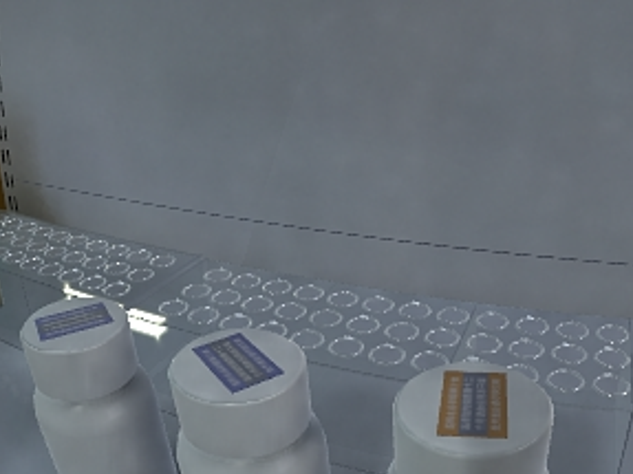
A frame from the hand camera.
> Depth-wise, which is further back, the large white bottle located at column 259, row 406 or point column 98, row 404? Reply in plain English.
Point column 98, row 404 is deeper.
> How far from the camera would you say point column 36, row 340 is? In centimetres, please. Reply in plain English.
18.6 cm.
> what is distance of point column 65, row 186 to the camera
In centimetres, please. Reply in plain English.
Point column 65, row 186 sits about 51.7 cm away.
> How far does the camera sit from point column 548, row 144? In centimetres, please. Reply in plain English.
32.5 cm, roughly.
